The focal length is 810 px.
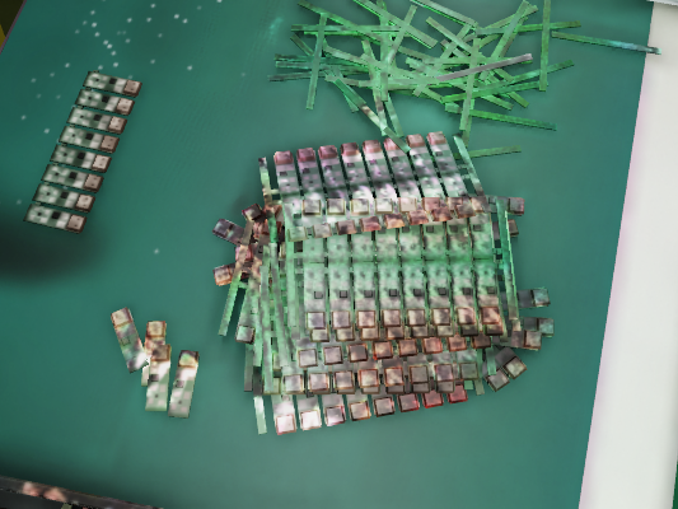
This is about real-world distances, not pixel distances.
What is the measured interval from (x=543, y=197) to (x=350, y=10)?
15.9cm

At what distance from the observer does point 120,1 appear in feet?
1.582

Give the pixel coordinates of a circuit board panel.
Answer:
[448, 174]

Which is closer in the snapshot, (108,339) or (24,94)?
(108,339)

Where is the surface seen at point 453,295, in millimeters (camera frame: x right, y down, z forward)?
(55, 20, 389)

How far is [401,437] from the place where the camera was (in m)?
0.384

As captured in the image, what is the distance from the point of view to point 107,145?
444 millimetres

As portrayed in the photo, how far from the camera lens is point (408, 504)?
37.3 centimetres

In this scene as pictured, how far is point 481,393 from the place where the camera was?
389 millimetres

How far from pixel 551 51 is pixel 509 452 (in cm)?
22.7

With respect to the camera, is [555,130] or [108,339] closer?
[108,339]

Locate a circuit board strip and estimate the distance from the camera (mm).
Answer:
(66,219), 430 mm

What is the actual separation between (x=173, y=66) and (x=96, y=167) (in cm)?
7.5

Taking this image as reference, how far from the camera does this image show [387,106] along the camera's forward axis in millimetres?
446

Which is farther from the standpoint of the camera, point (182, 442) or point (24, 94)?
point (24, 94)

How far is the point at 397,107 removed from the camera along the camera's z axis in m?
0.450

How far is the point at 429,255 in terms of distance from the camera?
1.295ft

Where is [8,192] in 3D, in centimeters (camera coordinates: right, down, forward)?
(-17.7, -3.3, 43.9)

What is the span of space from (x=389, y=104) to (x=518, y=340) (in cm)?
14.7
